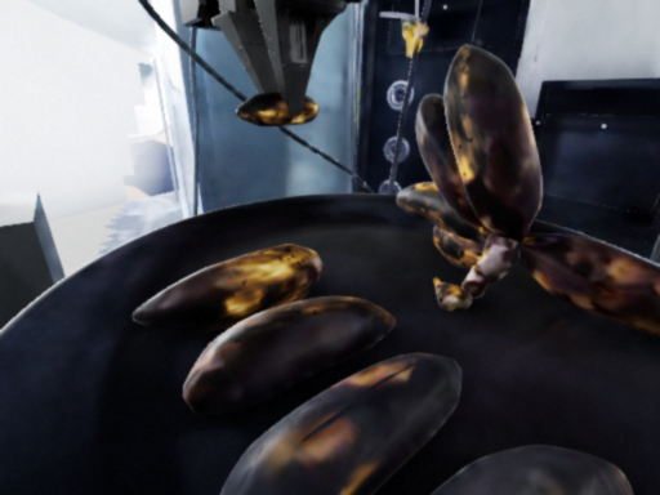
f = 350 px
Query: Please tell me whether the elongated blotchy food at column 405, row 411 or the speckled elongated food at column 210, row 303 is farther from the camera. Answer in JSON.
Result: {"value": "speckled elongated food"}
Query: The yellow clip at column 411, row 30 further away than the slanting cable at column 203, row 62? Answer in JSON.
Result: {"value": true}
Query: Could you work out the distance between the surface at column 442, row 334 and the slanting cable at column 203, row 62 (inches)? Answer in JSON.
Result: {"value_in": 12.1}
